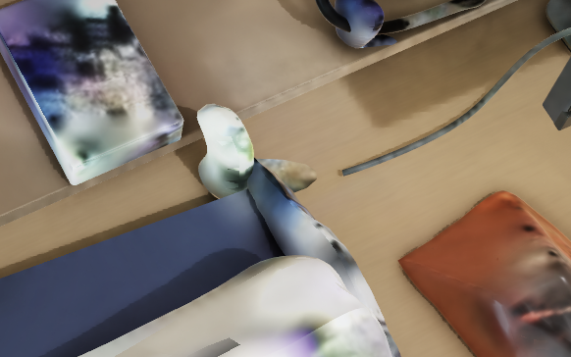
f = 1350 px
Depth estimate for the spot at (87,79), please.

about 31.9 in

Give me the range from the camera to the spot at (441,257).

about 32.4 in

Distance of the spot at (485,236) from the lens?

about 32.5 in

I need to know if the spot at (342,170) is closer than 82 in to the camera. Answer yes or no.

yes

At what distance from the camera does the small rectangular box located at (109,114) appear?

about 31.6 in

